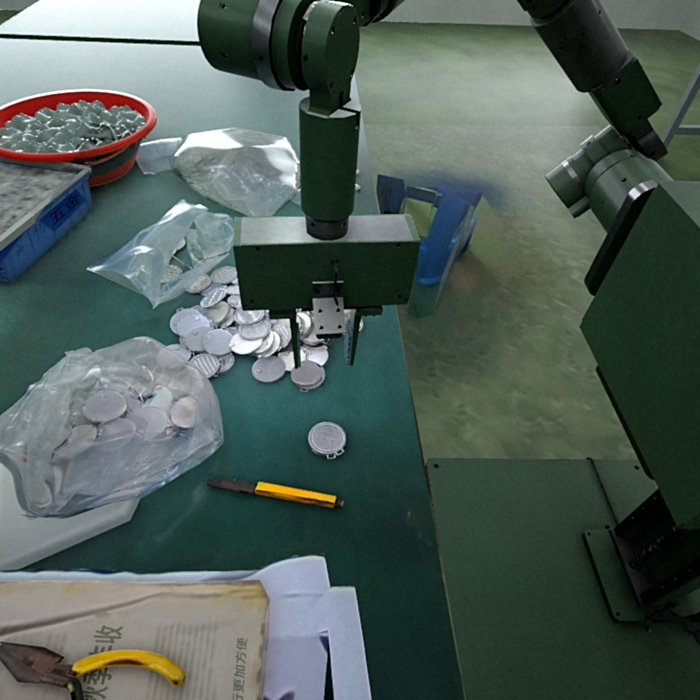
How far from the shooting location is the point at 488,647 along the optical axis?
0.849 m

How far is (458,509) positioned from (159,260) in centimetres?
76.3

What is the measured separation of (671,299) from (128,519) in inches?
22.14

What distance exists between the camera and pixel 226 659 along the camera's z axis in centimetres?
31.6

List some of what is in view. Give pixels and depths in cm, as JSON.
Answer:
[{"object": "metal disc", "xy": [321, 436], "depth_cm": 53.7}, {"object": "white paper sheets", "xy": [330, 612], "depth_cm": 33.1}, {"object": "plastic bag", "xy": [216, 168], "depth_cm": 87.1}, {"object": "yellow handled pliers", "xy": [45, 663], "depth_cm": 30.3}]

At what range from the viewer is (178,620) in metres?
0.330

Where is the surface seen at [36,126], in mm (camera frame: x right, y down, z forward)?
(-568, -406, 873)

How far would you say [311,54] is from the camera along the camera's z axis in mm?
293

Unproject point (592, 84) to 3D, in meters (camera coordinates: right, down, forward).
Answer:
(0.300, -0.328, 0.595)

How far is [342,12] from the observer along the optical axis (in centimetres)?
29.0

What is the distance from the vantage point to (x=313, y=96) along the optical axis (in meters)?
0.320

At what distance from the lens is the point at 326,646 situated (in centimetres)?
32.1

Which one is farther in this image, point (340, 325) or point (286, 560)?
point (340, 325)

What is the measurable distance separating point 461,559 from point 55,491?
0.766 meters

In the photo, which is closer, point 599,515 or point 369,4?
point 369,4

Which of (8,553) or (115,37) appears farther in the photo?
(115,37)

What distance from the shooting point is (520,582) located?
926mm

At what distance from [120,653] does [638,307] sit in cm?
54.9
